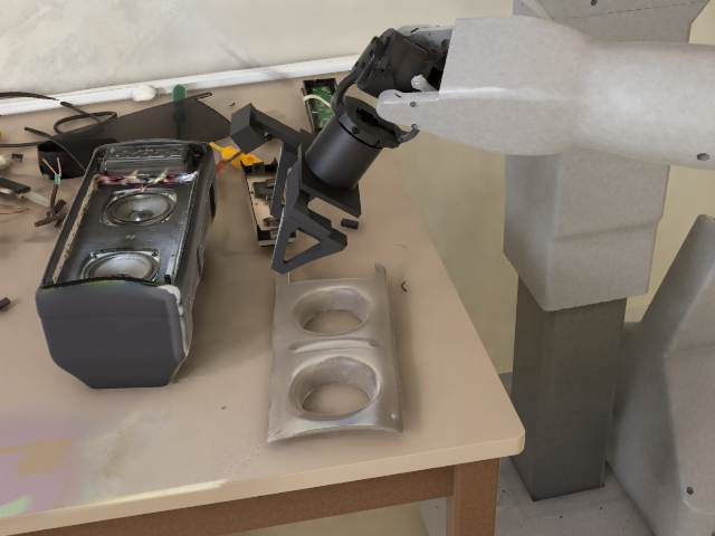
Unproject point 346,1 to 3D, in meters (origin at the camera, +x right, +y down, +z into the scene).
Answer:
(-0.017, -0.429, 1.688)

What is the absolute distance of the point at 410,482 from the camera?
100.8 cm

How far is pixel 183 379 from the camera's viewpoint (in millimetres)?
1059

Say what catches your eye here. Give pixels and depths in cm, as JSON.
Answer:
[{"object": "white cable trunking strip", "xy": [215, 83], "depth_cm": 166.5}, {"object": "dark brown cable", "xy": [53, 203], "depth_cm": 134.5}, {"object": "black speaker box", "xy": [129, 227], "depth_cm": 110.8}]

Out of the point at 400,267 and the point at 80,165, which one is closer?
the point at 400,267

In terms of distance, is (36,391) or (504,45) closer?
(504,45)

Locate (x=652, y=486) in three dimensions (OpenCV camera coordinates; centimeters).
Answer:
(43.8, 32.4, 155.4)

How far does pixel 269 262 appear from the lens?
1.236 m

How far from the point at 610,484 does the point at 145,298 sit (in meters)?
0.971

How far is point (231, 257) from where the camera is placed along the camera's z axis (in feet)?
4.095

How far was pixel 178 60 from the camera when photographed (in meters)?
1.671

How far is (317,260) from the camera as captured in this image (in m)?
1.237

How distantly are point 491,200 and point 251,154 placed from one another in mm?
633

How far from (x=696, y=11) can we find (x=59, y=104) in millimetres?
945

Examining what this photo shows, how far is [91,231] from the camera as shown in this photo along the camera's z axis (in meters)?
1.103

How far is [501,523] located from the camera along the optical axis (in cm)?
160.5

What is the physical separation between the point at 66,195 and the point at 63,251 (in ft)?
1.177

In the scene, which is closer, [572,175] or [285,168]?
[285,168]
